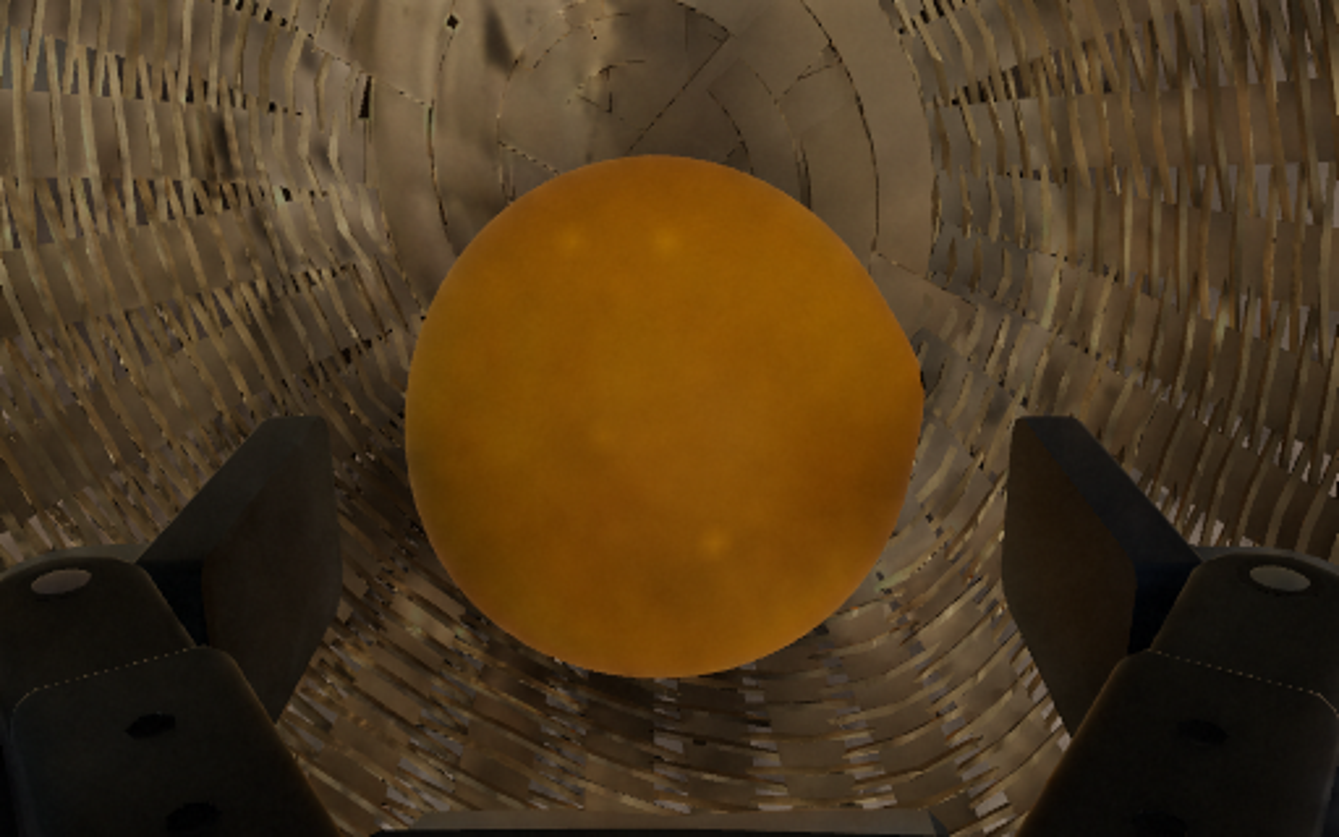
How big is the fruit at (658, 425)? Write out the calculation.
Actual size ≈ 5.3 cm
Endpoints: (598, 671), (724, 164)
Size in pixels = √((724 − 598)² + (671 − 164)²) = 522 px
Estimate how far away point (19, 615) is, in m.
0.087
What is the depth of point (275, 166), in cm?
16.2
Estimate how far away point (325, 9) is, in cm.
15.4
